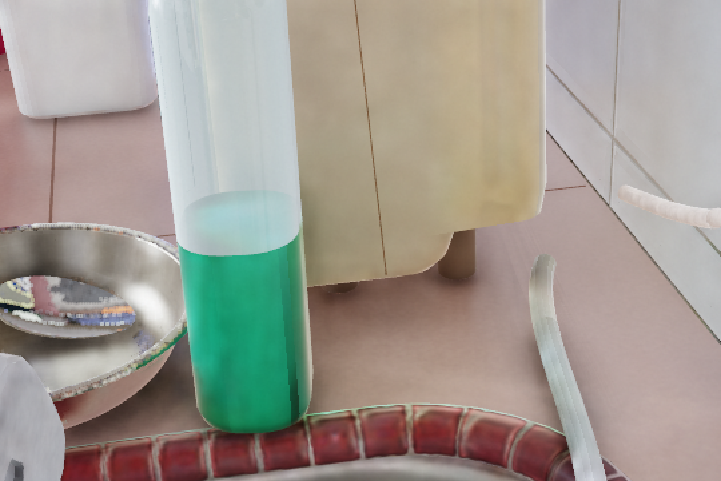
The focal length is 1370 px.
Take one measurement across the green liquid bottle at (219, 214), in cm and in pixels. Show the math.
True size ≈ 4.8 cm
Edges: (173, 218), (301, 209)
Size in pixels = √((301 − 173)² + (218 − 209)²) = 128 px
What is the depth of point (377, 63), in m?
0.535
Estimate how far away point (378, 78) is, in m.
0.538
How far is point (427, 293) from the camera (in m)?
0.630
